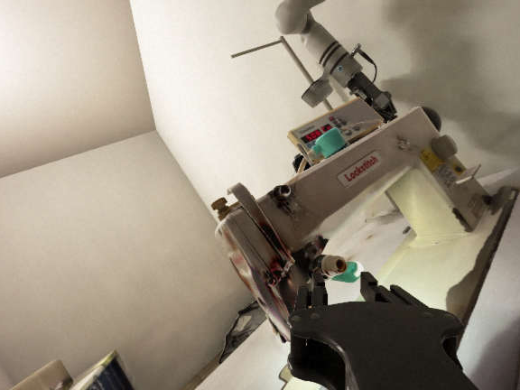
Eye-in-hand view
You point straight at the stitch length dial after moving 0.22 metres right and 0.14 metres up.
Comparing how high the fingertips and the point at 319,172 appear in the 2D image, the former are lower.
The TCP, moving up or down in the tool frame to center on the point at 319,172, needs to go 0.09 metres up.
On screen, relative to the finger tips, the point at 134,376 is lower.
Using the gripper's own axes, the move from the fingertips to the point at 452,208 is 0.22 metres right, 0.04 metres up and 0.17 metres forward.
